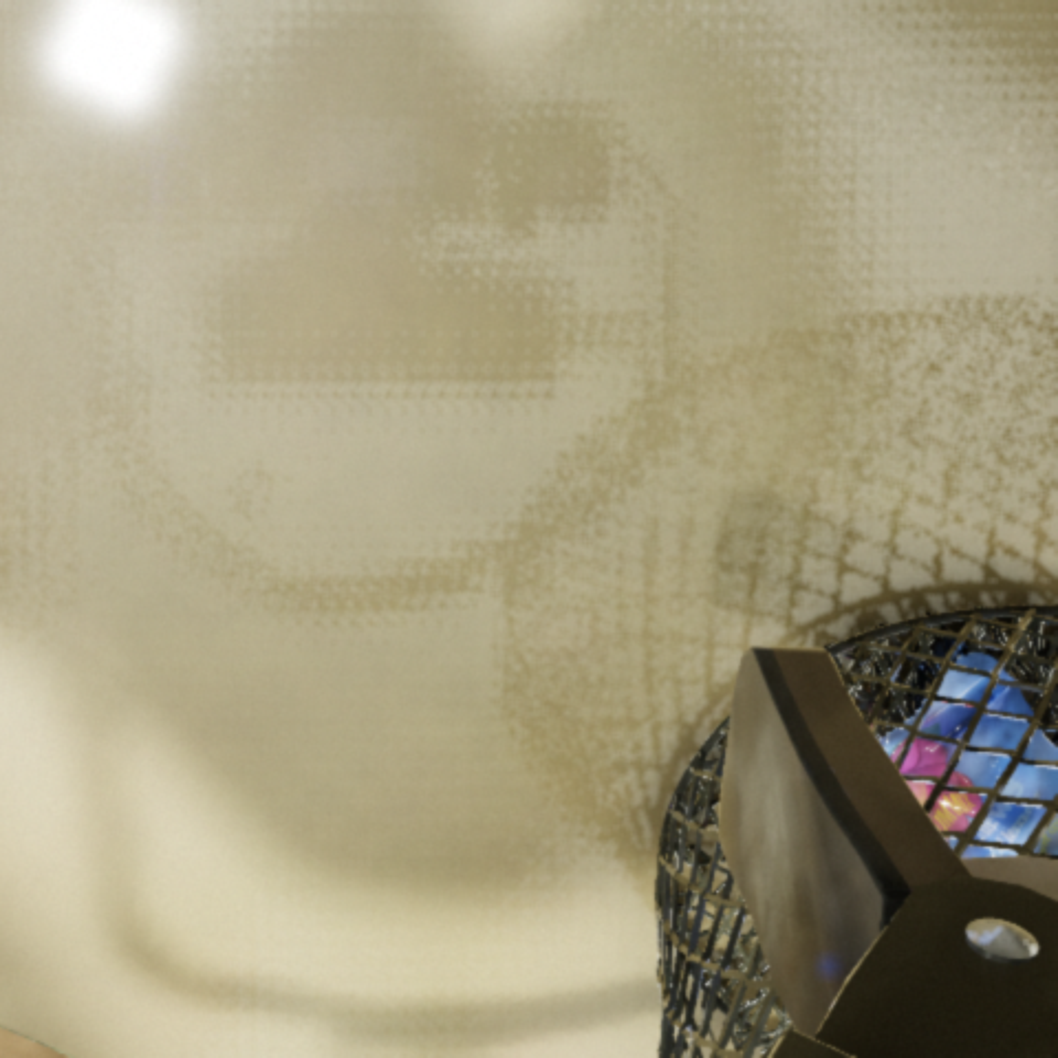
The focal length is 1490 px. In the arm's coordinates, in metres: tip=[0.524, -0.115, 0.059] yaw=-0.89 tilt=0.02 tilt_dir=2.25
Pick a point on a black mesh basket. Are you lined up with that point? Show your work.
Black mesh basket: at (922, 638)
Spot straight below the gripper: (334, 343)
Gap right in the picture: about 0.109 m
Gap up in the picture: about -0.053 m
Picture right, in the arm's axes = (cos(yaw), sin(yaw)) = (cos(-0.89), sin(-0.89)) = (0.629, -0.777)
Picture up, in the arm's axes = (-sin(yaw), cos(yaw)) = (0.777, 0.629)
Move = gap right * picture right + gap up * picture up = 0.109 * (0.629, -0.777) + (-0.053) * (0.777, 0.629) = (0.027, -0.118) m
Goal = tip + move = (0.524, -0.115) + (0.027, -0.118) = (0.551, -0.233) m
Distance to move = sqrt(0.027^2 + (-0.118)^2) = 0.121 m
Lined up (within 0.02 m)? 0.121 >= 0.02, so no
